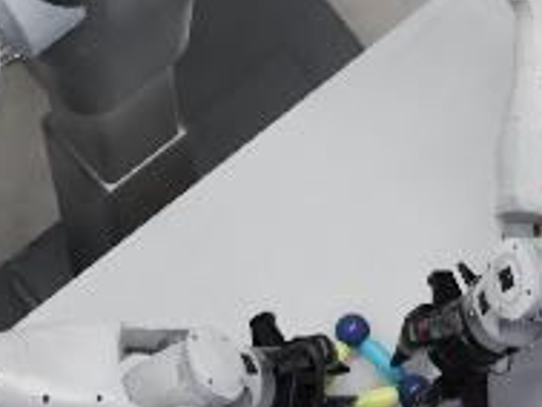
Query: What distance is there between the surface at (147, 302) and the surface at (96, 124)?
Result: 0.18 meters
Query: From where this photo was taken, how far away is the surface at (147, 302)?
Result: 3.81 meters
Query: How far is the surface at (98, 285) from where the picture was taken?
Result: 3.82 meters
Query: Looking at this photo, what's the depth of the surface at (81, 90)?
Result: 3.65 meters
Query: How far is the surface at (250, 61) from me, looking through this camera?
Result: 4.64 meters
Query: please estimate depth for the surface at (339, 336)
Result: 3.77 meters
